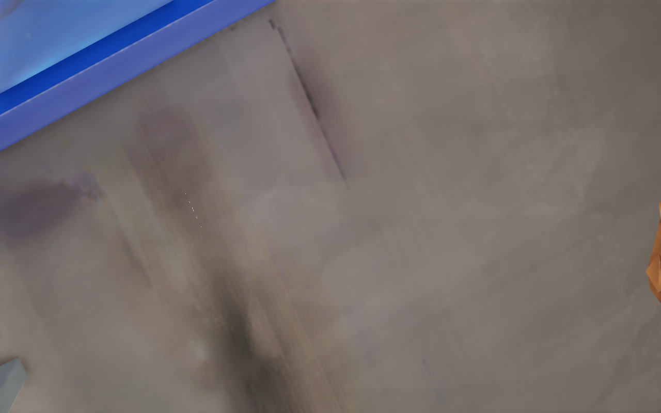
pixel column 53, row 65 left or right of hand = Left
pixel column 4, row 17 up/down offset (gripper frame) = 5 cm down
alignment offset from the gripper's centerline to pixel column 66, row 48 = 14 cm to the left; 10 cm down
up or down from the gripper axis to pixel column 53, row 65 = Down
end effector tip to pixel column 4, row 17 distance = 29 cm
